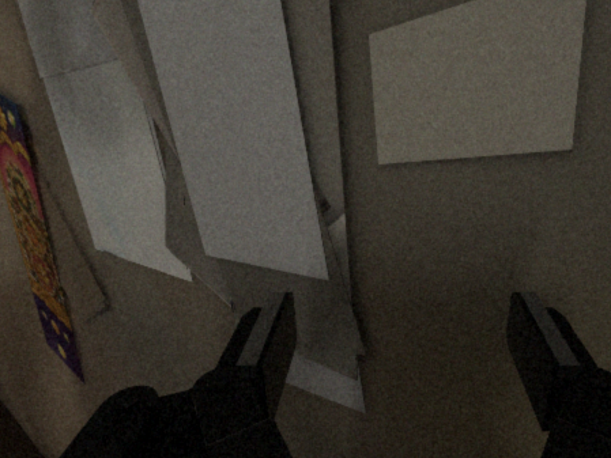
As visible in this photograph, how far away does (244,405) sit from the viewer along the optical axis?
101 mm

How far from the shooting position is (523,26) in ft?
0.531

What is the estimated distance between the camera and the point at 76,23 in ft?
1.368

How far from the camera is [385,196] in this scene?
0.800ft

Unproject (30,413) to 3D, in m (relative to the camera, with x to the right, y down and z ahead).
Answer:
(-0.662, 0.460, 1.271)

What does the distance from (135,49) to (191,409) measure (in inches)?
12.08

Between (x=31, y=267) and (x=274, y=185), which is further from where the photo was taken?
(x=31, y=267)

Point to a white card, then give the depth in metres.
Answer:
(242, 79), 0.273 metres

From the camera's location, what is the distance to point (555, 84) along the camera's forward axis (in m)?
0.160

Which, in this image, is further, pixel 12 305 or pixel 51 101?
pixel 12 305

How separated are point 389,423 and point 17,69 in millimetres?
554

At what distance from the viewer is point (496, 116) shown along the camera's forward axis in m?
0.182

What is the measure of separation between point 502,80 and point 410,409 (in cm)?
21.8

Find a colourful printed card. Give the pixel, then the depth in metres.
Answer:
(12,155), 0.647 metres

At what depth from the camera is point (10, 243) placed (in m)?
0.839

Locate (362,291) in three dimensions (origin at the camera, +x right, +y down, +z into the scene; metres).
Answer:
(0.040, 0.040, 0.283)

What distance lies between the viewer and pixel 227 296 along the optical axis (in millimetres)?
393

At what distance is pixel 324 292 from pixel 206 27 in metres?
0.183

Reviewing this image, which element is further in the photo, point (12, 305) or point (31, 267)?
point (12, 305)
